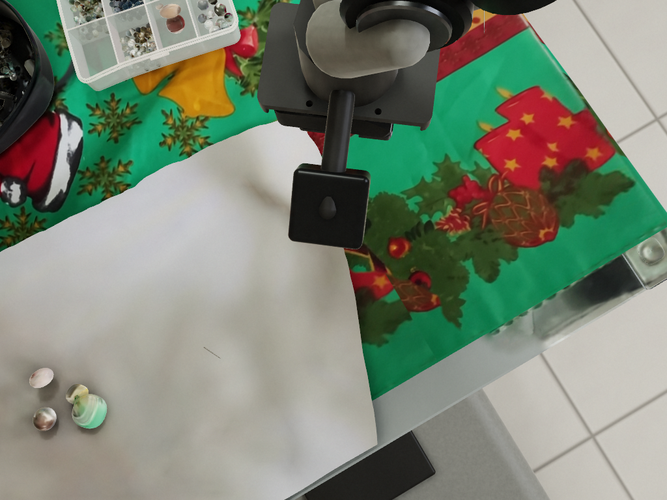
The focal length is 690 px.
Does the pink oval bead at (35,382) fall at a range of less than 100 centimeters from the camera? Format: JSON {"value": true}
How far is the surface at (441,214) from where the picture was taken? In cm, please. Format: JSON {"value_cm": 55.5}
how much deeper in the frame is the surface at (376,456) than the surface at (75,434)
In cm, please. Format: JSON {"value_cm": 57.8}
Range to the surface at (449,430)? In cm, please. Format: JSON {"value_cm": 111.5}
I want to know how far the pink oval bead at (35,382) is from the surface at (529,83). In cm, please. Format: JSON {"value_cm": 45.4}
